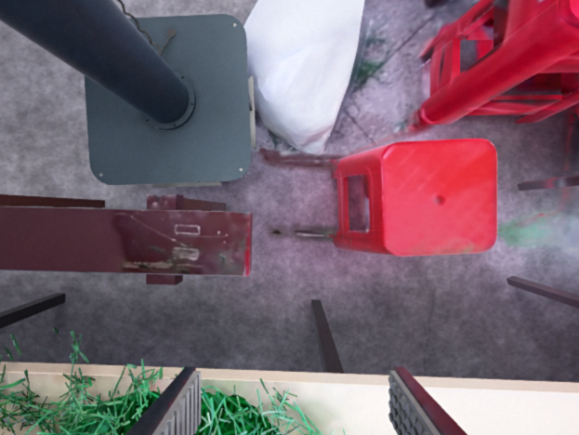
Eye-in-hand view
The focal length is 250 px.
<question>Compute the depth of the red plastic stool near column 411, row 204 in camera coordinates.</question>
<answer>~0.612 m</answer>
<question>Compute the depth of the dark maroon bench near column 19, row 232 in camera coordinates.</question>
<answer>~0.549 m</answer>
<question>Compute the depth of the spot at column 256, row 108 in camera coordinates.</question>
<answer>~1.019 m</answer>
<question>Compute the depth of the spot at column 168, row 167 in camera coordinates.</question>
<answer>~0.809 m</answer>
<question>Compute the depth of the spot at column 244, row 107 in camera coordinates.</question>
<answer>~0.801 m</answer>
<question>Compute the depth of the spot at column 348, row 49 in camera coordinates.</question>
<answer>~0.964 m</answer>
